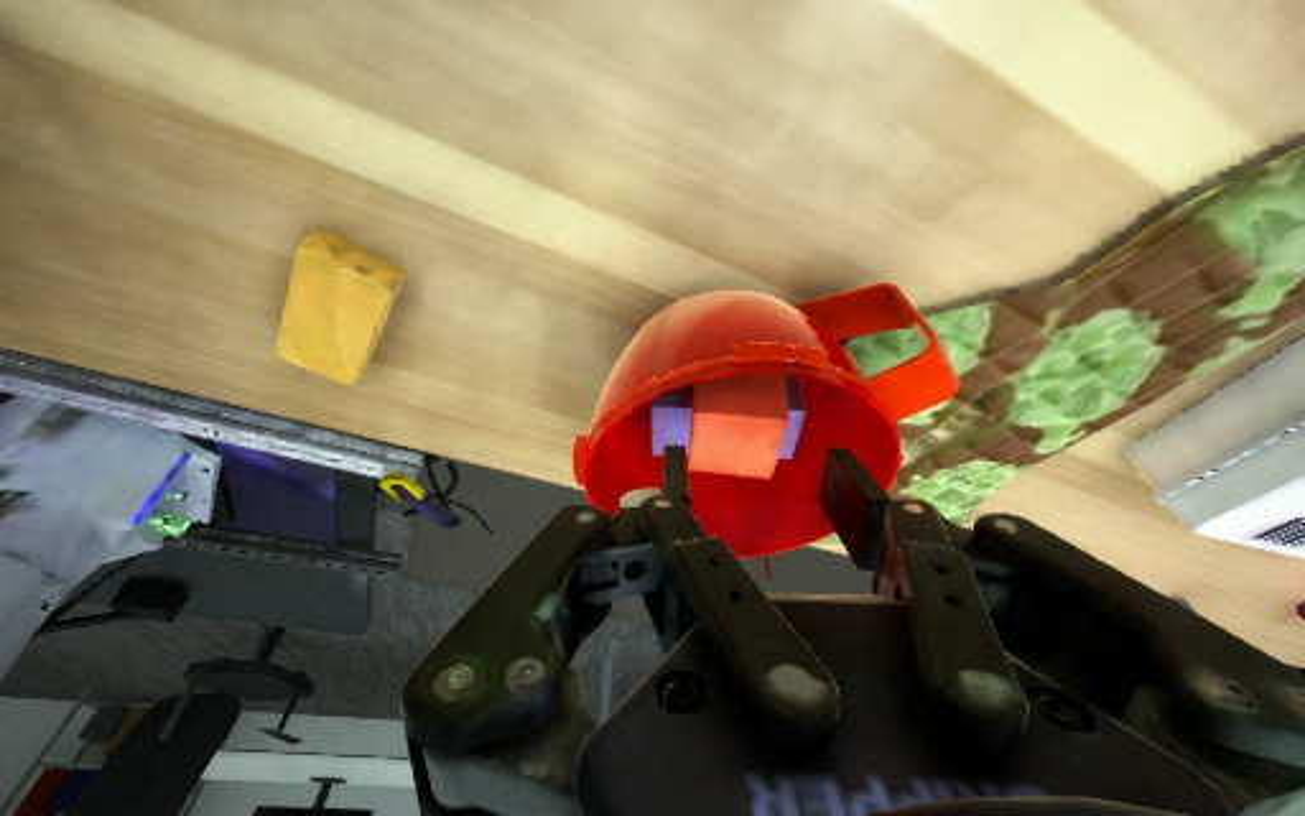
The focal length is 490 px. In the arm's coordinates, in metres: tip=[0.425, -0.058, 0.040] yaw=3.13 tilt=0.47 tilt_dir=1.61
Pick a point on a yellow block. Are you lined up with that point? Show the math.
Yellow block: pixel (350, 307)
Going straight down, the gripper lands at: (720, 298)
Gap right in the picture ≈ -0.171 m
Gap up in the picture ≈ 0.005 m
Picture right, in the arm's axes = (cos(yaw), sin(yaw)) = (cos(3.13), sin(3.13)) = (-1.000, 0.012)
Picture up, in the arm's axes = (-sin(yaw), cos(yaw)) = (-0.012, -1.000)
Move = gap right × picture right + gap up × picture up = -0.171 × (-1.000, 0.012) + 0.005 × (-0.012, -1.000) = (0.171, -0.007) m
Goal = tip + move = (0.425, -0.058) + (0.171, -0.007) = (0.596, -0.065) m
Length of the move = √(0.171² + (-0.007)²) = 0.171 m
Lined up (within 0.02 m)? 0.171 ≥ 0.02, so no
